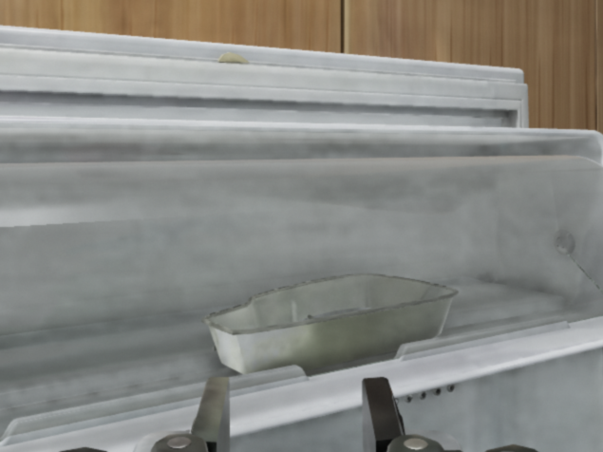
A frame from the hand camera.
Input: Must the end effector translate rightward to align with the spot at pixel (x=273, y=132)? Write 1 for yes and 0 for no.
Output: 0
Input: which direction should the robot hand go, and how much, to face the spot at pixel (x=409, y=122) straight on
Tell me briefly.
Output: The move is 77 millimetres right and 65 millimetres up.
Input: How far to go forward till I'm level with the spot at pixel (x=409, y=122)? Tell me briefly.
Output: 310 millimetres forward.
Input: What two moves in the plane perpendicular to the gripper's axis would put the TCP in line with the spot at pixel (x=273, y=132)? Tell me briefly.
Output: You'd move 11 millimetres left and 68 millimetres up.
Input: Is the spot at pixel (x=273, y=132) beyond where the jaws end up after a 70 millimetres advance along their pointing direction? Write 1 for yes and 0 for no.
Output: 1
